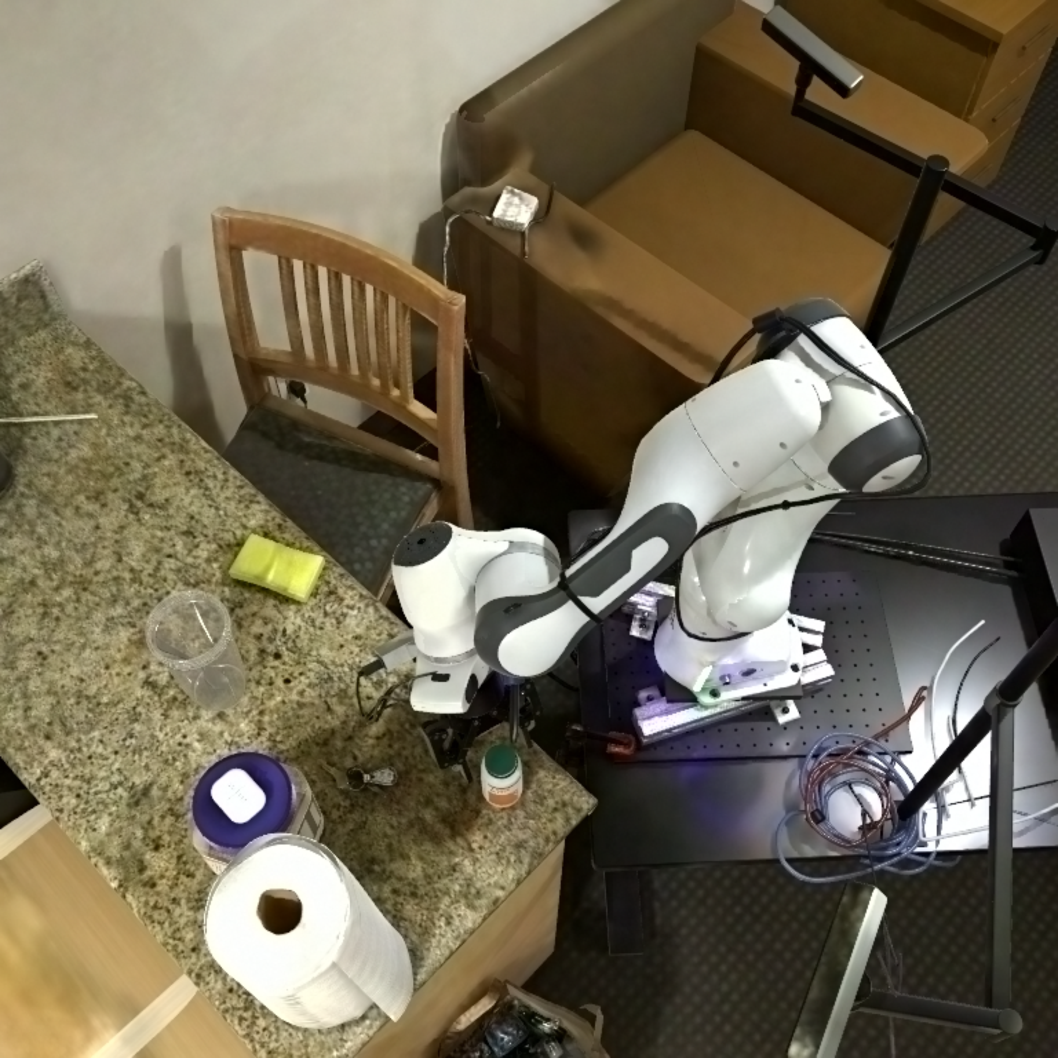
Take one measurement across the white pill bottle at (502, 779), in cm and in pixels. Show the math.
Real span ≈ 5.1 cm
Opposite edges: (481, 779), (522, 779)
Apparent span = 522 − 481 = 41 px
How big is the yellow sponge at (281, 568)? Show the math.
Real span ≈ 12.0 cm
Opposite edges: (239, 553), (316, 580)
Apparent span = √((316 − 239)² + (580 − 553)²) = 82 px
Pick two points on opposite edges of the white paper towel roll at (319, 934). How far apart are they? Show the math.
Real span ≈ 15.0 cm
Opposite edges: (256, 998), (364, 890)
Apparent span = √((364 − 256)² + (998 − 890)²) = 153 px
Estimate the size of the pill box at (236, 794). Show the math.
Real span ≈ 5.8 cm
Opposite edges: (220, 778), (256, 814)
Apparent span = √((256 − 220)² + (814 − 778)²) = 51 px
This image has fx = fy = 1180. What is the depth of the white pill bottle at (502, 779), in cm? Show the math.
Depth = focal length × real span ÷ apparent span = 1180 × 5.1 ÷ 41 = 146.8 cm
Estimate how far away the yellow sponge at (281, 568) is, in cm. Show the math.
Depth = focal length × real span ÷ apparent span = 1180 × 12.0 ÷ 82 = 172.7 cm
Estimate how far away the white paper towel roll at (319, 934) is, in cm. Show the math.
Depth = focal length × real span ÷ apparent span = 1180 × 15.0 ÷ 153 = 115.7 cm
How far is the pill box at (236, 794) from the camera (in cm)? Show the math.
Depth = focal length × real span ÷ apparent span = 1180 × 5.8 ÷ 51 = 134.2 cm
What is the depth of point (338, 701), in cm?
158.3
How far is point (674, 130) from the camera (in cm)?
292.3
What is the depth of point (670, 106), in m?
2.837
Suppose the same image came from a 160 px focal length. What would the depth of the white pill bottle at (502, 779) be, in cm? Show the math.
Depth = focal length × real span ÷ apparent span = 160 × 5.1 ÷ 41 = 19.9 cm
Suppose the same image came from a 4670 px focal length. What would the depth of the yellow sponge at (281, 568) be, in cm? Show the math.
Depth = focal length × real span ÷ apparent span = 4670 × 12.0 ÷ 82 = 683.4 cm
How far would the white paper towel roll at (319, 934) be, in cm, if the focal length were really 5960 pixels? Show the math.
Depth = focal length × real span ÷ apparent span = 5960 × 15.0 ÷ 153 = 584.3 cm
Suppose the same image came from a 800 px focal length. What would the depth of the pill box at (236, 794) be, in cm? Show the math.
Depth = focal length × real span ÷ apparent span = 800 × 5.8 ÷ 51 = 91.0 cm
